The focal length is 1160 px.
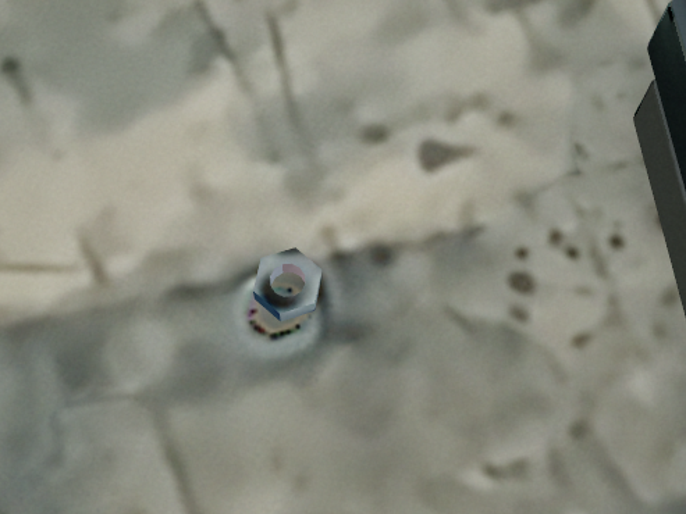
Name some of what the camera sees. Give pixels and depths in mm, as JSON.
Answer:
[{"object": "small steel nut", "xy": [292, 306], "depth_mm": 291}]

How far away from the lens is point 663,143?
27.6 cm

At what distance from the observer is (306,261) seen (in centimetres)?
29.5

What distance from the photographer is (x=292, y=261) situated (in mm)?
295

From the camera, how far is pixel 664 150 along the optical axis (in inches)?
10.84
